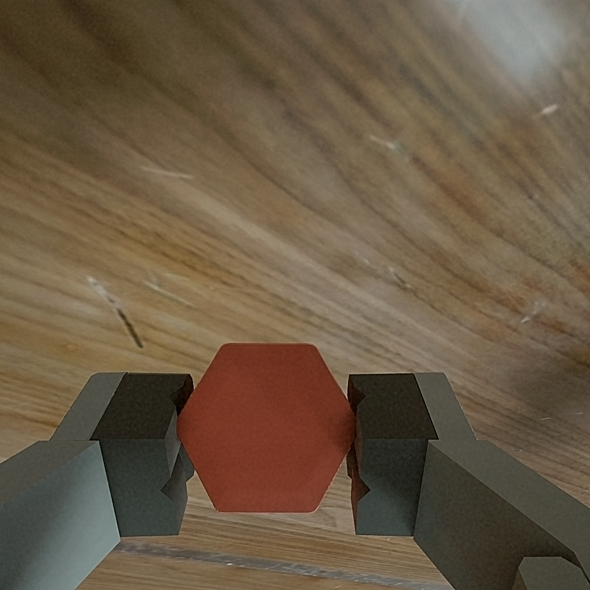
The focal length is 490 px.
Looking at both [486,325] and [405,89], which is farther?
[486,325]

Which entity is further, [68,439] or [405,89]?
[405,89]

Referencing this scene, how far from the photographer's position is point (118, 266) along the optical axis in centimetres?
15.8

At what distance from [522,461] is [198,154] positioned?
27.5 cm

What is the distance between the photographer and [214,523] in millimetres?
315

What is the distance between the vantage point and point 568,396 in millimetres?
252

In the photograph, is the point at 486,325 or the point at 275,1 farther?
the point at 486,325

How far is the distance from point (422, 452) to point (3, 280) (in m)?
0.146

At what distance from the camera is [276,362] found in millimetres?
69

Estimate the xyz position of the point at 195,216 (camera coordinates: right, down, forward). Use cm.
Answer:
(-3.0, -2.3, 14.8)

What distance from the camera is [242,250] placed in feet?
0.523

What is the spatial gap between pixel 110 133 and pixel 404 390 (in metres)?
0.101

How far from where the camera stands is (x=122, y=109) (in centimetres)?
12.3

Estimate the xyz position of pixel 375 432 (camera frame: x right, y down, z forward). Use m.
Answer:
(0.010, 0.018, 0.063)

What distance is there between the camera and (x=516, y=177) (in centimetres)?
15.2

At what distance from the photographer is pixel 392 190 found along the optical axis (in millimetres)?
149

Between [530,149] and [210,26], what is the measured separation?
96 millimetres

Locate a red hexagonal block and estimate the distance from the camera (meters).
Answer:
[240, 413], 0.068 meters
